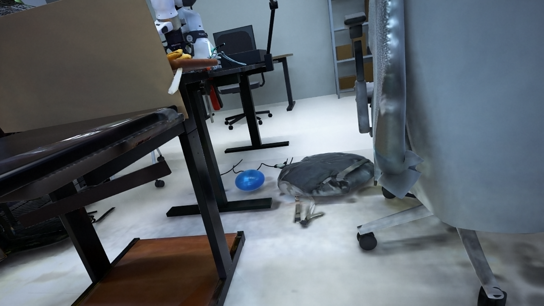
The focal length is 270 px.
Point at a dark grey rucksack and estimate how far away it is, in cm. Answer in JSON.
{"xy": [309, 180], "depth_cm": 134.7}
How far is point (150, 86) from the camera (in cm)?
65.6
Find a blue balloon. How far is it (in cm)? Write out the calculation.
Pixel: (253, 180)
Endpoints: (235, 180), (264, 180)
Size in the image = 264 − 235 = 29 px
Real size ≈ 17.4 cm
Distance = focal length × real size ÷ size in the image = 270 × 17.4 ÷ 29 = 162.0 cm
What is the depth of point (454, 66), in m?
0.496
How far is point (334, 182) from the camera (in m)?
1.305
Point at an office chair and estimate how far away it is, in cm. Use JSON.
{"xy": [471, 244], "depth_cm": 76.3}
